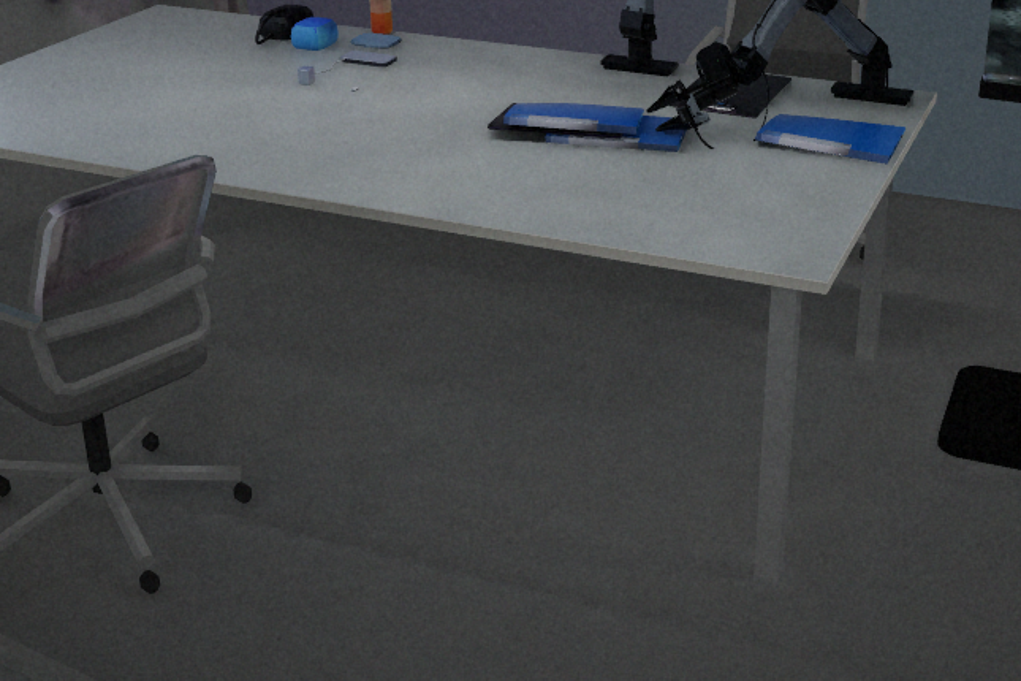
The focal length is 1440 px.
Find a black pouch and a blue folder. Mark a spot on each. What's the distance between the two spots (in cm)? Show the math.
Black pouch: pixel (274, 27), depth: about 400.9 cm
Blue folder: pixel (526, 116), depth: about 329.2 cm
Gap across the image: about 80.1 cm
Depth gap = 400.9 - 329.2 = 71.7 cm
Total distance = sqrt(gap across the image^2 + depth gap^2) = sqrt(80.1^2 + 71.7^2) = 107.5 cm
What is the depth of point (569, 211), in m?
2.93
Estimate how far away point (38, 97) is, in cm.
356.2
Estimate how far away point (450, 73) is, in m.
3.76
